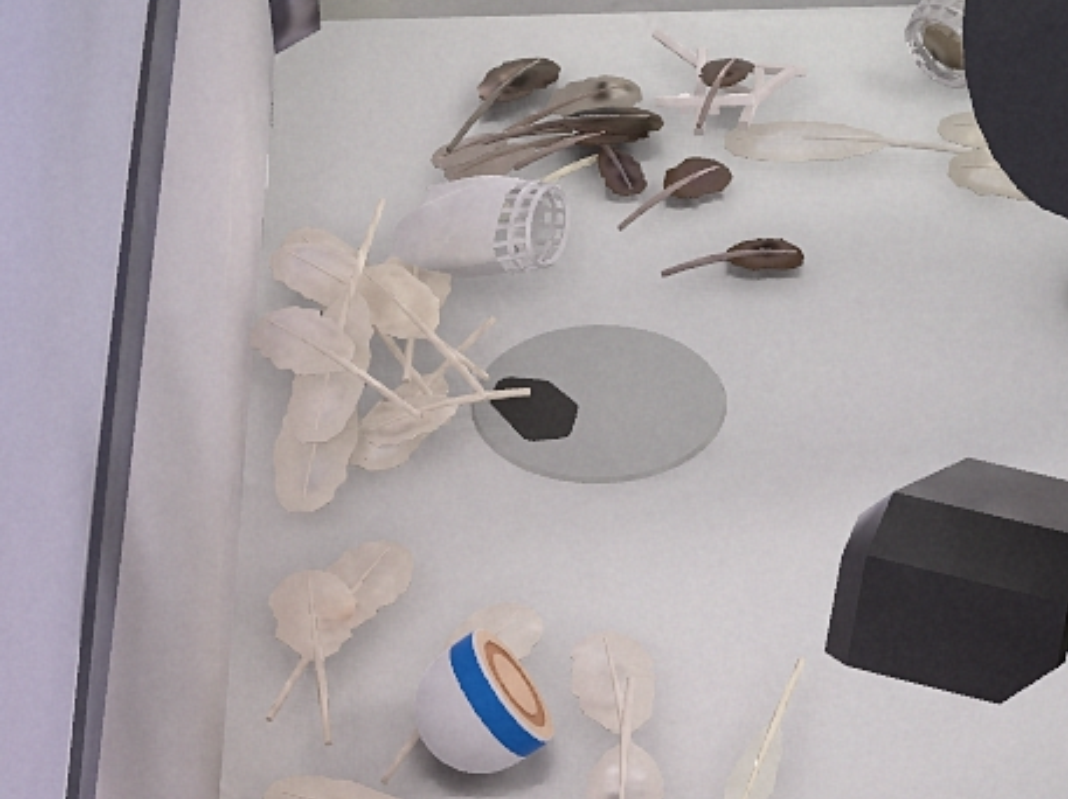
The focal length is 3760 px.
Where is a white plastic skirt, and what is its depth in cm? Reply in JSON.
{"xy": [459, 244], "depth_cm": 87.9}
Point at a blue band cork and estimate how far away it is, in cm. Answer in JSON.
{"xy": [496, 727], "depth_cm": 73.9}
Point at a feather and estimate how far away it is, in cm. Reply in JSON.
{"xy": [756, 776], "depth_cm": 75.2}
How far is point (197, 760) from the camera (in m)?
0.713
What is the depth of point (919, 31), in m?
0.956
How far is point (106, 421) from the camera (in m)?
0.619
